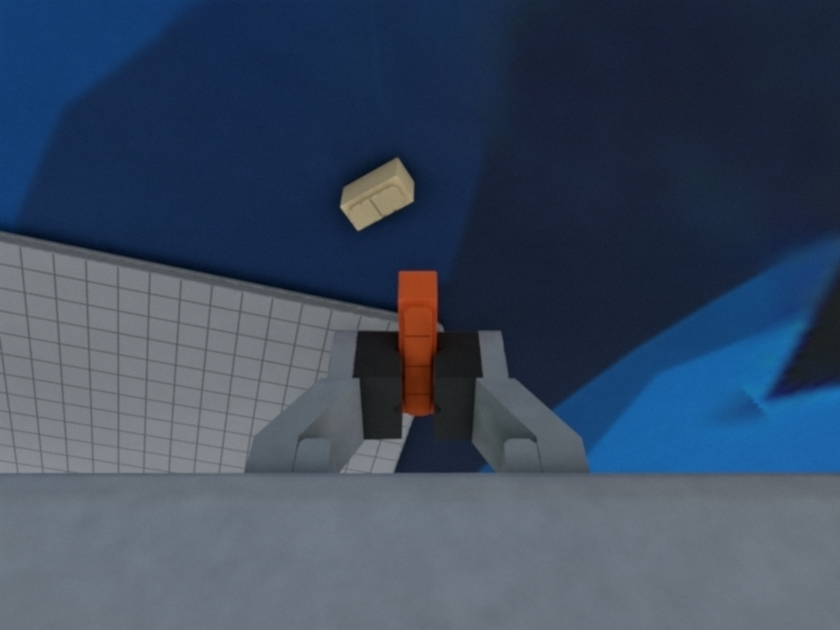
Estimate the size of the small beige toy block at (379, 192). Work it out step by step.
Actual span ≈ 1.8 cm
Edges: (344, 213), (410, 176)
Apparent span = √((410 − 344)² + (213 − 176)²) = 76 px
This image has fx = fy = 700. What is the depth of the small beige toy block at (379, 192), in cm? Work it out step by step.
Distance = focal length × actual span / apparent span = 700 × 1.8 / 76 = 16.6 cm
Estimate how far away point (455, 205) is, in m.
0.174
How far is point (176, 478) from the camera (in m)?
0.105
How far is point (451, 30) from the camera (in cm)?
14.9
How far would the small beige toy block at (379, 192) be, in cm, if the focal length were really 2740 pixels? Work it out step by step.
Distance = focal length × actual span / apparent span = 2740 × 1.8 / 76 = 64.9 cm
